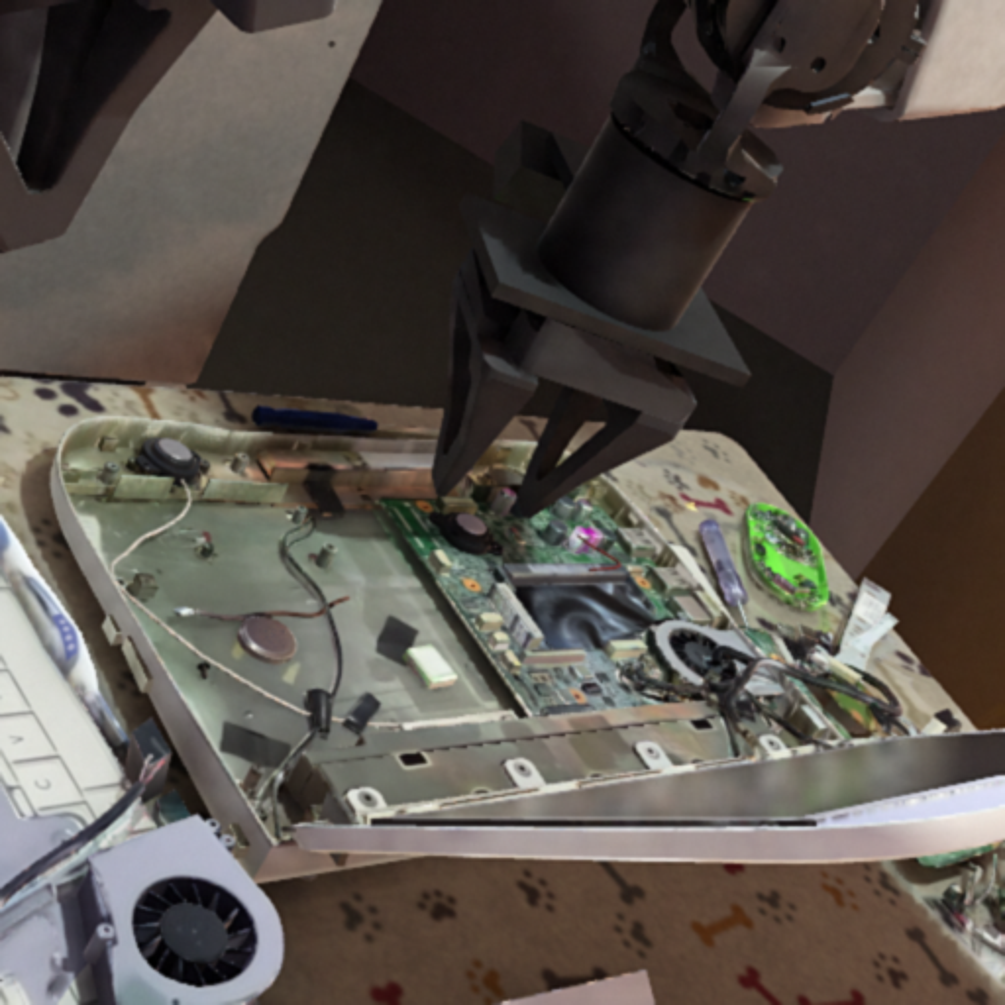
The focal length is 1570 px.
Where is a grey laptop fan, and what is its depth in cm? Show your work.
Position in the image: (183, 939)
Opposite edges: (82, 927), (272, 903)
Size in pixels = sqrt((272 - 82)**2 + (927 - 903)**2) = 192 px
Physical size ~ 4.8 cm
Depth = focal length * physical size / size in pixels = 1570 * 4.8 / 192 = 39.2 cm
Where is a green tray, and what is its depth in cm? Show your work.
Position in the image: (784, 564)
Opposite edges: (741, 514), (828, 600)
Size in pixels = sqrt((828 - 741)**2 + (600 - 514)**2) = 122 px
Physical size ~ 6.1 cm
Depth = focal length * physical size / size in pixels = 1570 * 6.1 / 122 = 78.5 cm
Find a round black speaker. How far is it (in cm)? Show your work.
Position in the image: (452, 527)
Opposite edges: (430, 514), (503, 551)
Size in pixels = sqrt((503 - 430)**2 + (551 - 514)**2) = 82 px
Physical size ~ 3.2 cm
Depth = focal length * physical size / size in pixels = 1570 * 3.2 / 82 = 61.3 cm
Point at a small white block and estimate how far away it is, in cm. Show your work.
Position in the image: (430, 664)
Opposite edges: (414, 647), (445, 686)
Size in pixels = sqrt((445 - 414)**2 + (686 - 647)**2) = 50 px
Physical size ~ 1.7 cm
Depth = focal length * physical size / size in pixels = 1570 * 1.7 / 50 = 53.4 cm
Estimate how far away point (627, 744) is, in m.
0.54
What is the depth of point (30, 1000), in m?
0.37
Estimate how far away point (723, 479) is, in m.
0.80
